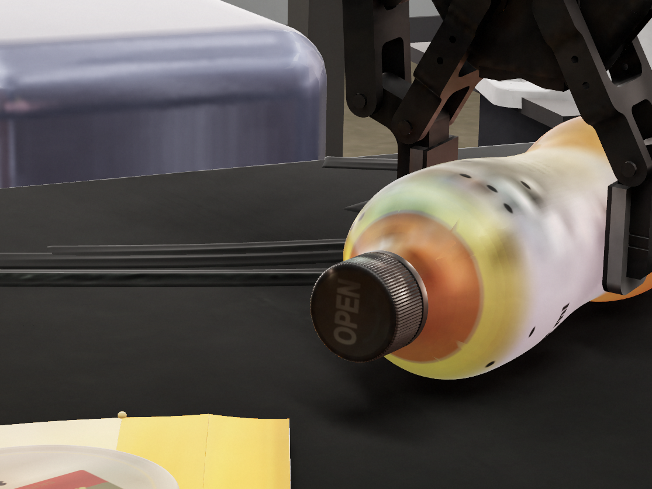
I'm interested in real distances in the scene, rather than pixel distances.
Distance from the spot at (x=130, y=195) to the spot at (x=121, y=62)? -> 0.196 metres
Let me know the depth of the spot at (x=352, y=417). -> 0.714 metres
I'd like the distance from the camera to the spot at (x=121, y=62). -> 1.162 metres
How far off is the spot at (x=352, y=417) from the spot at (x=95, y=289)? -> 0.162 metres
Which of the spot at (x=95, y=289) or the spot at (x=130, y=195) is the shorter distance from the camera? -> The spot at (x=95, y=289)
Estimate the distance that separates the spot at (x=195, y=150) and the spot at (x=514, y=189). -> 0.469 metres
